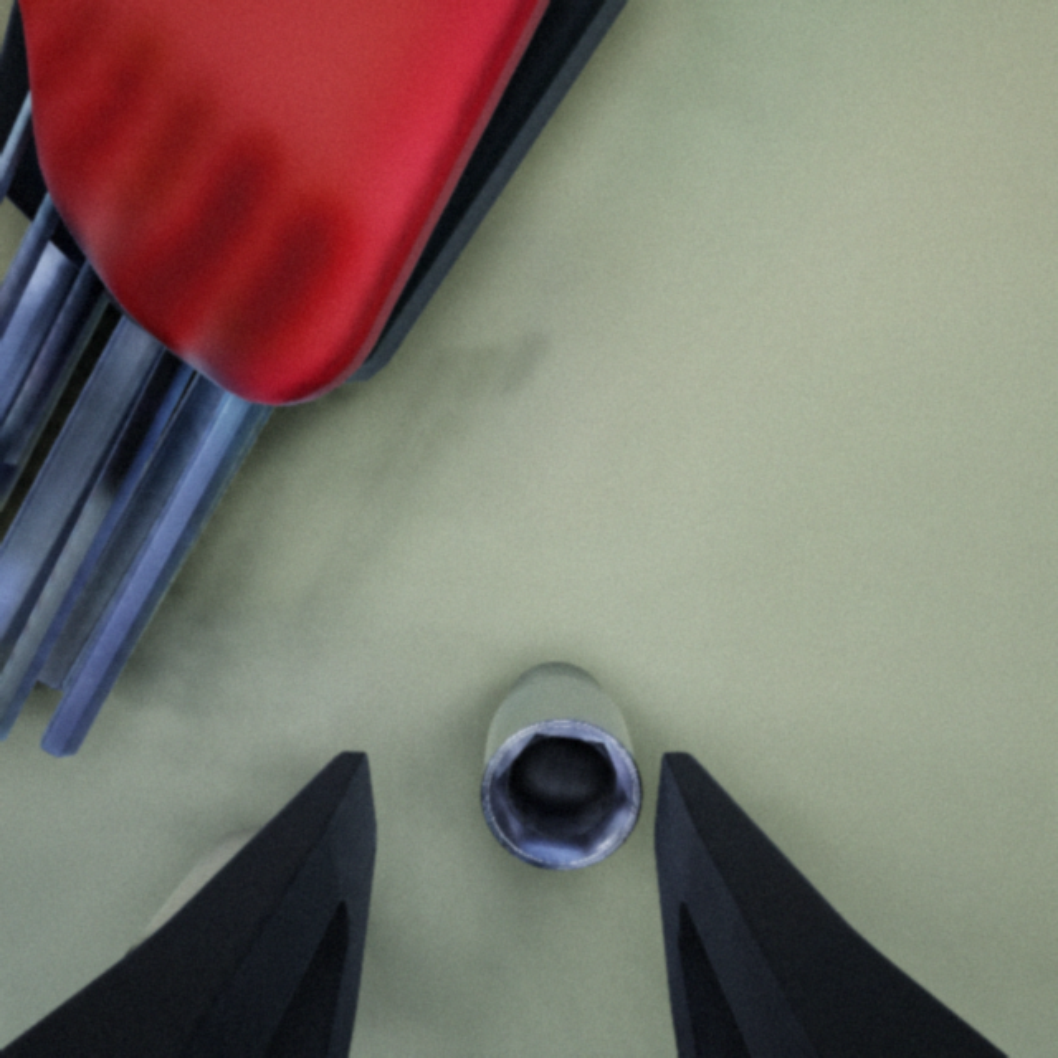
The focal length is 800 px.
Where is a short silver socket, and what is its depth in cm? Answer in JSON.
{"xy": [552, 772], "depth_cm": 9.4}
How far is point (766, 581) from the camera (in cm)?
10.8
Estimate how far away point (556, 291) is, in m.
0.102
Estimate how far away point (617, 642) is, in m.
0.109
